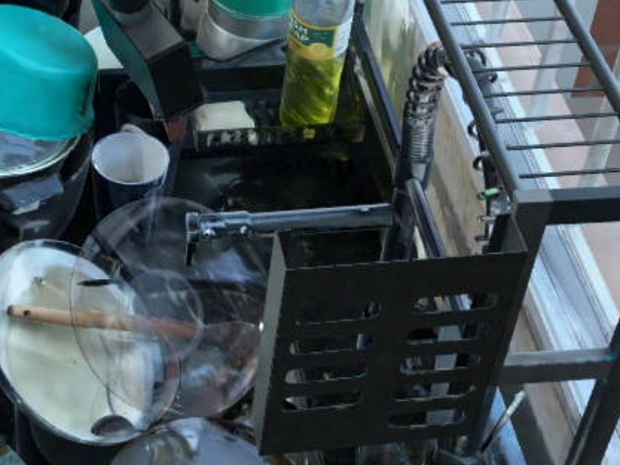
Camera-to-teal plastic bowl @ (21, 63) range, in centimetres? A rough figure will do. Number only.
139
depth of point (54, 329)
Use centimetres. A rough figure will do. Number only.
146
Tell me the distance between the camera and point (127, 440). Use centimetres. A rough figure will do. Number only.
139
Please give distance of the teal plastic bowl @ (21, 63) from point (292, 24). Use centimetres. A rough figure will do. Number only.
27
Judging from the image, how far is point (36, 233) from point (30, 28), in centimetres? A rough figure will do. Number only.
21
how far away is point (283, 352) from the camera in this shot
Use centimetres. A rough figure will do. Number only.
82
What is the distance between the camera and point (28, 213), in centimetres? A rough figure will do. Number only.
140
